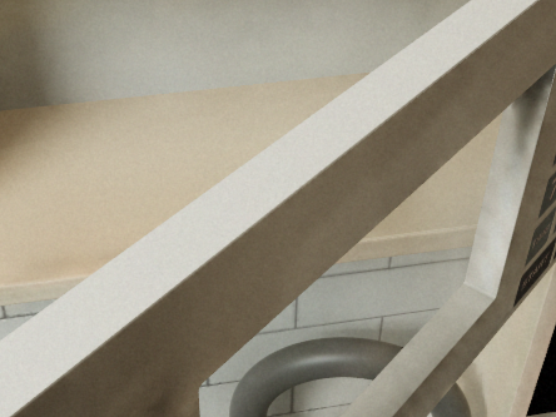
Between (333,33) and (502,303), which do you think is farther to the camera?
(333,33)

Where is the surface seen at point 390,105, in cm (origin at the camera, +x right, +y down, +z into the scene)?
(1.9, -1.7, 14.8)

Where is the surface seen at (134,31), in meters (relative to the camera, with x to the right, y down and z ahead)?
(-0.057, -0.070, 0.354)

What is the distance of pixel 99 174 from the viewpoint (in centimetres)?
33.2

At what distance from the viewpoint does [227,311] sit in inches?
5.11

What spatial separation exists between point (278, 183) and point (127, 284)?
0.096 feet

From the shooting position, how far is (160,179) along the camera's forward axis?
0.330 meters

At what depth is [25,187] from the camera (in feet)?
1.069

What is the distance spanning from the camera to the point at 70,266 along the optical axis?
11.58 inches

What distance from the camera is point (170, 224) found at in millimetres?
125

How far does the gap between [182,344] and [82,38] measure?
251 millimetres

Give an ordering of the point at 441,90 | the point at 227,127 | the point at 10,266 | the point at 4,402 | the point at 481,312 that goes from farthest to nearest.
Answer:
the point at 227,127 > the point at 10,266 > the point at 481,312 > the point at 441,90 > the point at 4,402

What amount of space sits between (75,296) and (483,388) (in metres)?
0.397

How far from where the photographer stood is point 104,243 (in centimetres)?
30.3

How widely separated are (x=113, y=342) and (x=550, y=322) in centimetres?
33.2

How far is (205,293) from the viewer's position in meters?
0.123

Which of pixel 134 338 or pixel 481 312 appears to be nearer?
pixel 134 338

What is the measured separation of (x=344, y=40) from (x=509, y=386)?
0.636 ft

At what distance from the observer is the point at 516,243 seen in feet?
0.806

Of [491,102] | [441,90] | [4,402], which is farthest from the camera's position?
[491,102]

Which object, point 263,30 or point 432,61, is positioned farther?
point 263,30

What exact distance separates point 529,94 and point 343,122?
0.087 m

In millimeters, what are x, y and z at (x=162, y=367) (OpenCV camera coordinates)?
(-16, 22, 122)
